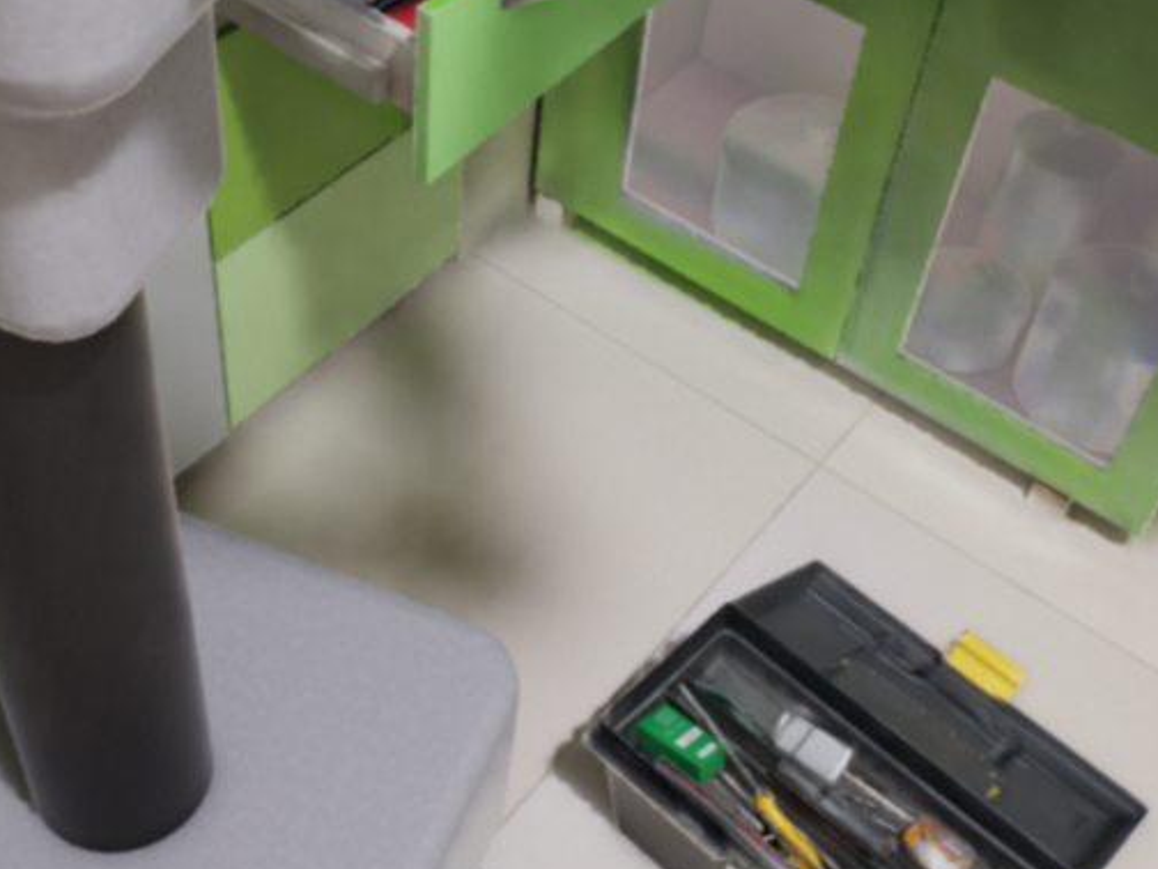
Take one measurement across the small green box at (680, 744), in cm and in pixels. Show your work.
Actual size ≈ 7.6 cm
Edge pixels: (645, 718), (718, 772)
Apparent size = √((718 − 645)² + (772 − 718)²) = 91 px
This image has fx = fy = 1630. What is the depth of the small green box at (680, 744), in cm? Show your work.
Distance = focal length × actual size / apparent size = 1630 × 7.6 / 91 = 136.1 cm
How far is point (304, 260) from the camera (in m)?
1.663
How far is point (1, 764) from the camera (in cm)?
118.6
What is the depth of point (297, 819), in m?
1.174
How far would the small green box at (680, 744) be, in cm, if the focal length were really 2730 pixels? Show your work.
Distance = focal length × actual size / apparent size = 2730 × 7.6 / 91 = 228.0 cm
